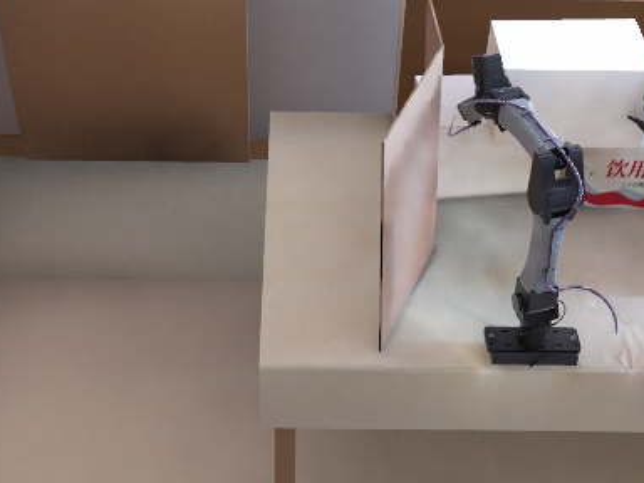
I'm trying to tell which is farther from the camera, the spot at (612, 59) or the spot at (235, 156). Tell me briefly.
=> The spot at (235, 156) is more distant.
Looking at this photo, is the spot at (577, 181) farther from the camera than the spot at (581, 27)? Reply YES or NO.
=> NO
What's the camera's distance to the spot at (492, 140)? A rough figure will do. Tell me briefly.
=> I'd estimate 2.5 m.
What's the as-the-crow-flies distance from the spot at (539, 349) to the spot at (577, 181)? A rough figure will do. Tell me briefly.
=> Around 0.4 m.
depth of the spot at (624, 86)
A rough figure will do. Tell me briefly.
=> It's about 2.4 m away.
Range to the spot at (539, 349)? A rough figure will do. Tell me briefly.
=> Roughly 2.3 m from the viewpoint.
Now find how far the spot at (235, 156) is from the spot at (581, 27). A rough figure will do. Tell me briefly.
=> I'd say 1.8 m.
